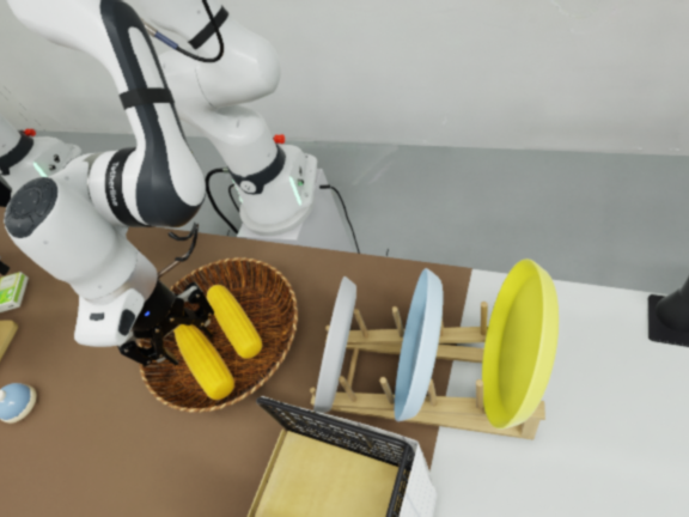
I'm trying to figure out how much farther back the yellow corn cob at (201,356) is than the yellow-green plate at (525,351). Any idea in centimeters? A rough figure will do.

22 centimetres.

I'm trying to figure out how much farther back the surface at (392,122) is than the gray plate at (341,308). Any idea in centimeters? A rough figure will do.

143 centimetres.

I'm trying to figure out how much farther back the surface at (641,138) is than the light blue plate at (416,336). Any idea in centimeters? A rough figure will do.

105 centimetres.

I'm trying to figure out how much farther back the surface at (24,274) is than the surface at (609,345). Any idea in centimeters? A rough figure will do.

34 centimetres.

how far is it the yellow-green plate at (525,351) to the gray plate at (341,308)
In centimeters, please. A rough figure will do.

21 centimetres.

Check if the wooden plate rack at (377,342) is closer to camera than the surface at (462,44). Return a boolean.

True

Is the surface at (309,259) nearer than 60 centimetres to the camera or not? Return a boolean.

False

